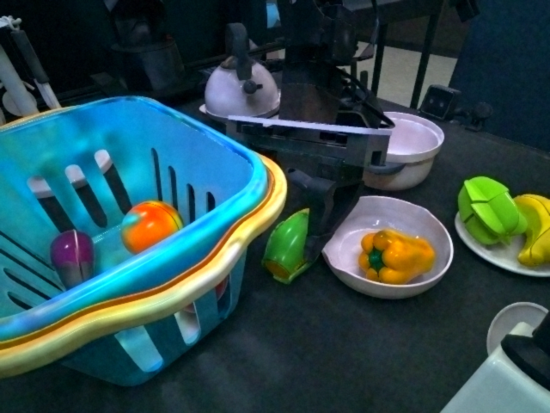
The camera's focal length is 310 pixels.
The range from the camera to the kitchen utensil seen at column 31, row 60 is 0.373 m.
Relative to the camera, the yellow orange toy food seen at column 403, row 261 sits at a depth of 0.241 m.
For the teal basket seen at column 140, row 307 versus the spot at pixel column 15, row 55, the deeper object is the spot at pixel column 15, row 55.
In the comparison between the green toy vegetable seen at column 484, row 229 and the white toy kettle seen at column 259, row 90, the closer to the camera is the green toy vegetable.
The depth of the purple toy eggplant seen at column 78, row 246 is 0.293 m.
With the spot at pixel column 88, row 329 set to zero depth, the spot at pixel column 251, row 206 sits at 0.057 m.
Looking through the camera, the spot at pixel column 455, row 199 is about 0.366 m away.
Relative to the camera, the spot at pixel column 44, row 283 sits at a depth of 0.254 m.
